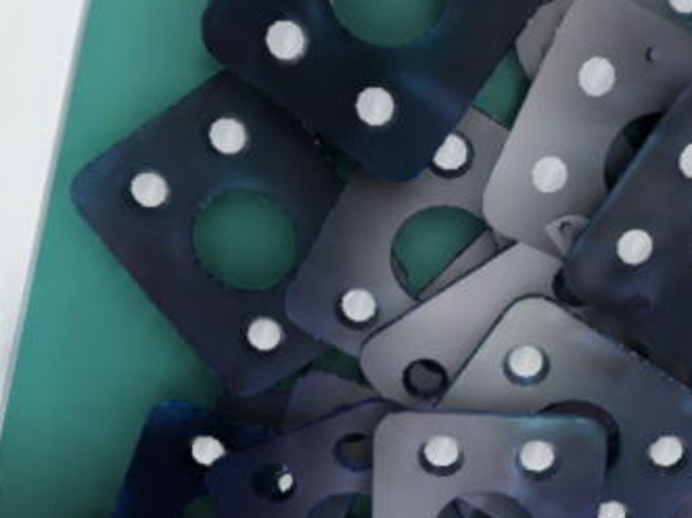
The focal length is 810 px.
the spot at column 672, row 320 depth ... 14.4 centimeters.
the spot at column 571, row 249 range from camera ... 14.2 centimeters.
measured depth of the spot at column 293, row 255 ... 17.0 centimeters.
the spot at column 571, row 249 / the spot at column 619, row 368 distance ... 2.6 centimeters.
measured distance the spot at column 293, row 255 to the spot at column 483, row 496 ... 6.2 centimeters.
